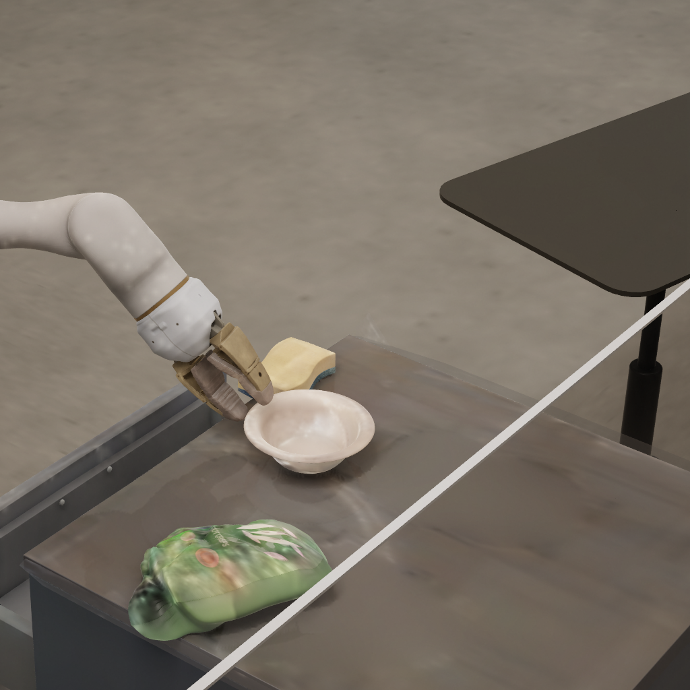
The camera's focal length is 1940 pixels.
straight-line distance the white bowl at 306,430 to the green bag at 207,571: 1.1 feet
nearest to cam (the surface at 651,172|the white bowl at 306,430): The white bowl at 306,430
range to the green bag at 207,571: 6.6 feet
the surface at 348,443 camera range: 7.4 feet
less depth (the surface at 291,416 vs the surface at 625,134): The surface at 291,416
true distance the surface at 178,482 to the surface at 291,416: 0.6 feet
